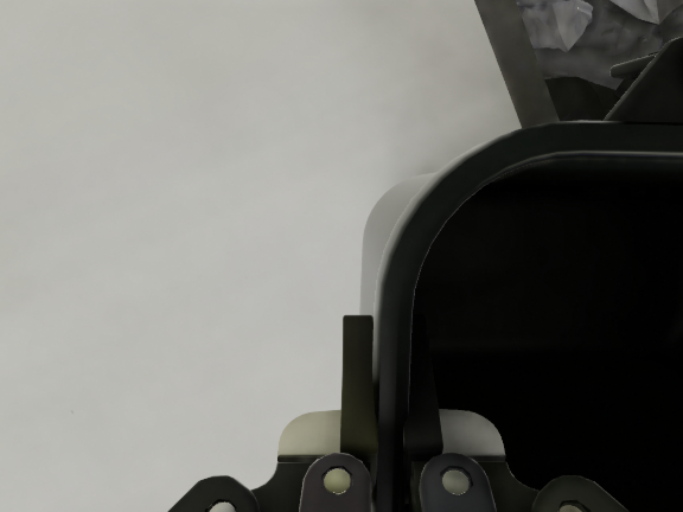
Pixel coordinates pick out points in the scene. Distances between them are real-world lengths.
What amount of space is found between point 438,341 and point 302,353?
0.118 metres

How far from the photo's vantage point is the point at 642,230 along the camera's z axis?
0.265 metres

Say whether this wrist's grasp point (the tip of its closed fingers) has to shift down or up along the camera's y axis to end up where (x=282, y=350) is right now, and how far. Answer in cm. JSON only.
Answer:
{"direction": "down", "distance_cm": 4.2}

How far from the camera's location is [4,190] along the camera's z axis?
0.383 meters

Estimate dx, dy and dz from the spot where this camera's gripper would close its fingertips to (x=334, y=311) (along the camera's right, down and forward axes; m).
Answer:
(-0.015, 0.014, 0.212)

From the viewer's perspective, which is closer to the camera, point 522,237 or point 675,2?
point 522,237

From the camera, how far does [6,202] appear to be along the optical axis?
0.385m

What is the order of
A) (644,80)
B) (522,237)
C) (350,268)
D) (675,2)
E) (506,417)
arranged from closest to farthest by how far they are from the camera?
(644,80)
(506,417)
(522,237)
(350,268)
(675,2)

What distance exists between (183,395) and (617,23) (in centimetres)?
46.9

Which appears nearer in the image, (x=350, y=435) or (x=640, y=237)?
(x=350, y=435)

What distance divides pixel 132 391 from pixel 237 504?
13.48 inches

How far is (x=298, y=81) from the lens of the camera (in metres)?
0.320

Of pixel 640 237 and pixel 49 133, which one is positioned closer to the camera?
pixel 640 237

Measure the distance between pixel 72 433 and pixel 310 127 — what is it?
0.986 feet

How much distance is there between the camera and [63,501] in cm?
43.4

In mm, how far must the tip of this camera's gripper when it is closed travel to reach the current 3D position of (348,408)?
31

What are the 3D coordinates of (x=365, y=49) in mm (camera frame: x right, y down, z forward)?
(14, -120, 307)

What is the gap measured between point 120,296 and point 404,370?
327 millimetres

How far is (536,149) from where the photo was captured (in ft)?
0.307

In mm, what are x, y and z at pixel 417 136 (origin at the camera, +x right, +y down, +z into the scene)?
(45, -70, 311)

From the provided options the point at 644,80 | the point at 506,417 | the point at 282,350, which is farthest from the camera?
the point at 282,350

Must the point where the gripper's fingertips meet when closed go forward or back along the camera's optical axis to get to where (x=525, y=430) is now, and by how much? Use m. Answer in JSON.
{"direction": "forward", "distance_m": 0.080}

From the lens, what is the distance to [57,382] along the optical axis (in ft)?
1.343

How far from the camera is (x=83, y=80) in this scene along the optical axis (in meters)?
0.351

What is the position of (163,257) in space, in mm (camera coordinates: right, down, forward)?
(-121, 1, 366)

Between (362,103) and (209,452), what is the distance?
0.269 metres

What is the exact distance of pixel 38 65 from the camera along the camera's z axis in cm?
35.6
